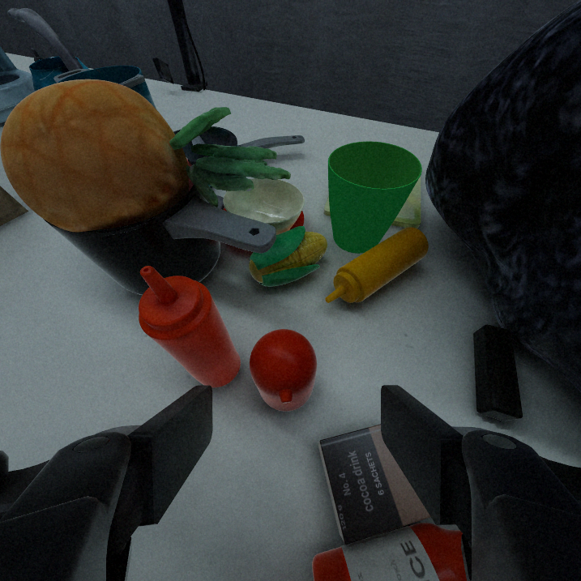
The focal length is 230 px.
Question: Work out how far left or right the green cup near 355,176 is from the claw. I need it in inches. Number only. Count left as positive.
Answer: -2.3

Question: How far do you have to raise or lower the gripper, in its own frame, to point straight at the green cup (inches)? Number only. Use signs: + is up.
Answer: 6.9

Question: The gripper needs to line up with the red squeeze sauce bottle near 197,331; what side-to-side move does that take (inches)? Number only. Positive means left.
Answer: 1.9

Question: Seen from my wrist camera, is the pineapple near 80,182 above or below my line, and how far (inches)? Number only. Positive means up.
Answer: 4.3

Question: If the jaws kept going straight ahead, would they pass within 2 inches of the toy corn? True or false?
Answer: false

Question: Calculate the end-effector-frame translation, excluding approach, that aligns the gripper with the yellow squeeze bottle near 410,241. I need it in inches. Number only. Use signs: + is left and up.
Answer: (-4.0, 3.9)

Question: How deep is the red squeeze sauce bottle near 197,331 relative to the fingertips, in the gripper's pointing direction (inches)? Number only.
Answer: 0.6

Question: Per the end effector's camera, does it need to go up or down to point at the red squeeze sauce bottle near 197,331?
Answer: up

